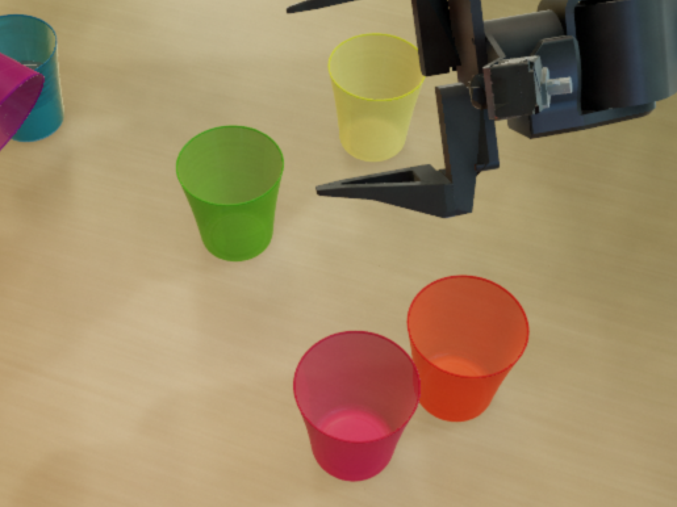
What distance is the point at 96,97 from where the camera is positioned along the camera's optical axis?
83.5 cm

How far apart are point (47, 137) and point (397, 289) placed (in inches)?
12.87

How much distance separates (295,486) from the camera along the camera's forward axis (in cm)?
62.5

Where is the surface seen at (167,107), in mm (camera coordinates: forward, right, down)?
(830, -148, -127)

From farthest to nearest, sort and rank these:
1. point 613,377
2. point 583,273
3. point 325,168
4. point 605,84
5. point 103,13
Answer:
1. point 103,13
2. point 325,168
3. point 583,273
4. point 613,377
5. point 605,84

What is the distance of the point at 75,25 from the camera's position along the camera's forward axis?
892mm

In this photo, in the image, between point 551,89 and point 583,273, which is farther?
point 583,273

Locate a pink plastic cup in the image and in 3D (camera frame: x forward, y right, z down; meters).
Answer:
(356, 438), at (0.645, 0.012, 0.124)

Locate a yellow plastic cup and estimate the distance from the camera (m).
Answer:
(360, 74), 0.793 m

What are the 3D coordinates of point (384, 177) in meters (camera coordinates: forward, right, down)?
(0.572, 0.027, -0.045)

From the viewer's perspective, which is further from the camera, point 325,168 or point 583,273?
point 325,168

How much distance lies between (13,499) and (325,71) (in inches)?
17.75

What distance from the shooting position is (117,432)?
645 millimetres

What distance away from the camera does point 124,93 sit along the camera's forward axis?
0.839 m

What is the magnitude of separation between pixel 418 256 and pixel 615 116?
0.777 ft

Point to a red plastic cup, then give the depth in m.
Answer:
(489, 335), 0.654 m

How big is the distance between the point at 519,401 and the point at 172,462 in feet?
0.788

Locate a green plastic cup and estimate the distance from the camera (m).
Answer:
(237, 209), 0.664 m

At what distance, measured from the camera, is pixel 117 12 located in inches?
35.60

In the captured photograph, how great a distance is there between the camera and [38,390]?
0.663 metres

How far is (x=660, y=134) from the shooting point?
0.822 metres
